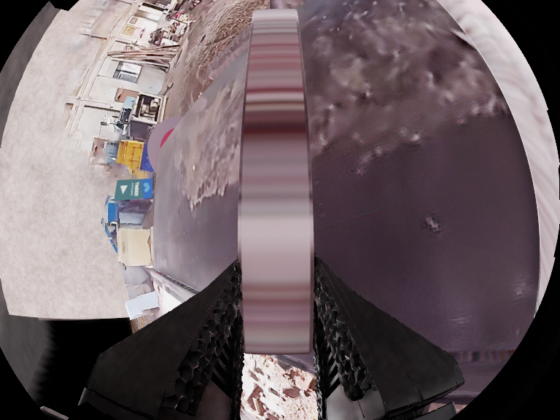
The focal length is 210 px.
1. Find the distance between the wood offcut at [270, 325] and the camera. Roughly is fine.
approx. 8cm
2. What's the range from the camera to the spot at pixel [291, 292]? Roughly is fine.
approx. 8cm
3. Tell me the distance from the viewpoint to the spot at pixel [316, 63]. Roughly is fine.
approx. 13cm
